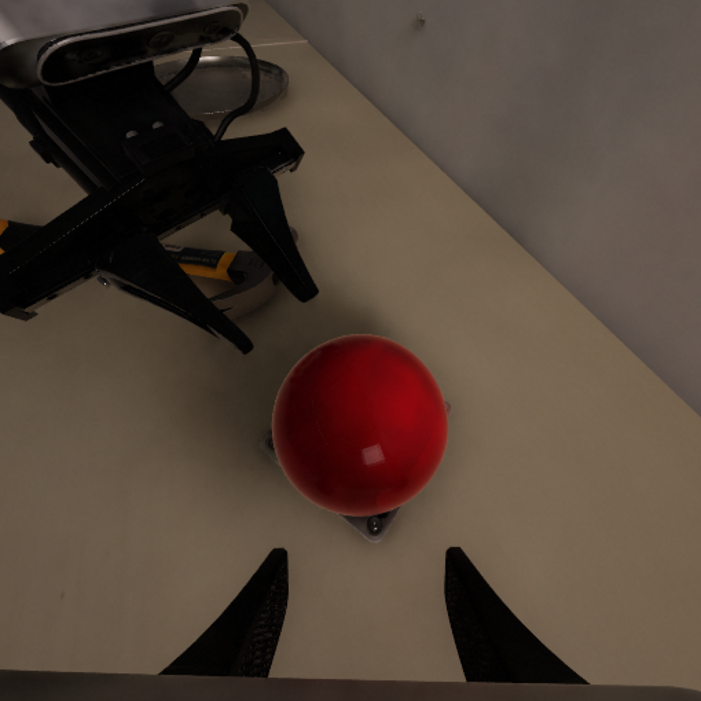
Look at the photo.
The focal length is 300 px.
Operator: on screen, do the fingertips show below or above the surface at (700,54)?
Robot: below
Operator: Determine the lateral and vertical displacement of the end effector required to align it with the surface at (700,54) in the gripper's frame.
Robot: right 175 mm, then up 239 mm
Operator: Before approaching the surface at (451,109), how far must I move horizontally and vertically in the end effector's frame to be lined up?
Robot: right 94 mm, then up 327 mm
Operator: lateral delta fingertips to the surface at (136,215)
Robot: left 111 mm
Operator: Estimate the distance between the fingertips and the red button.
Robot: about 70 mm
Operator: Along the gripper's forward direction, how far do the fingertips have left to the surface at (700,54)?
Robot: about 43 mm
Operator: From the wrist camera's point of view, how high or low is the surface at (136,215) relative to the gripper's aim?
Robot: up 151 mm
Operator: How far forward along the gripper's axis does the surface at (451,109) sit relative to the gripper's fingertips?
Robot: about 227 mm
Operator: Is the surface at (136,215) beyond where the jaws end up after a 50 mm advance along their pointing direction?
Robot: no
